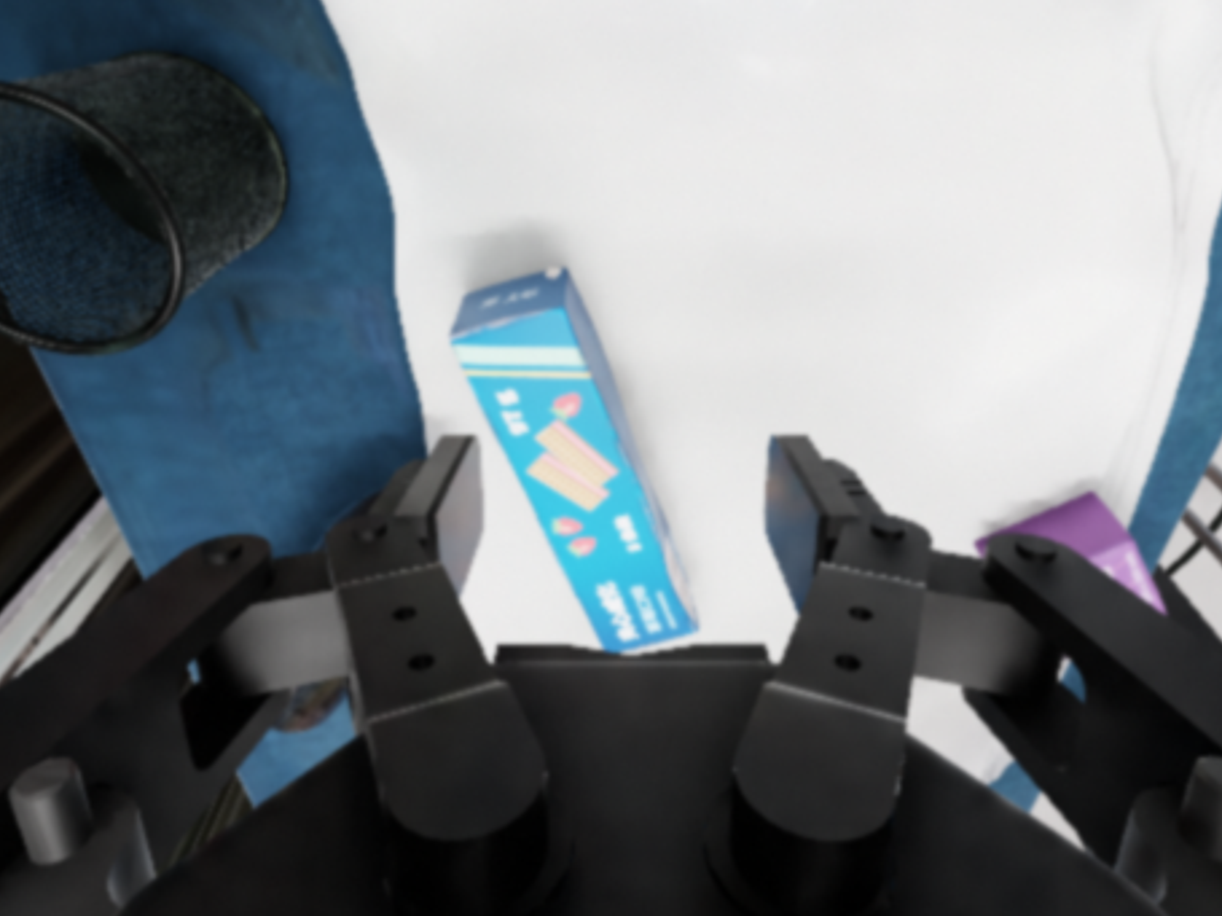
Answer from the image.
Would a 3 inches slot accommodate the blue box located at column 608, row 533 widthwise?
yes
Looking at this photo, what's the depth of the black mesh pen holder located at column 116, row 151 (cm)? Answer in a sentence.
The depth of the black mesh pen holder located at column 116, row 151 is 23 centimetres.
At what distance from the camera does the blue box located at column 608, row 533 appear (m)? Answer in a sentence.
The blue box located at column 608, row 533 sits 0.38 metres from the camera.
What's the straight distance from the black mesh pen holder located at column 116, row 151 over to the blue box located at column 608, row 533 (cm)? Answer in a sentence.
Measured in 3D, the distance from the black mesh pen holder located at column 116, row 151 to the blue box located at column 608, row 533 is 25 centimetres.
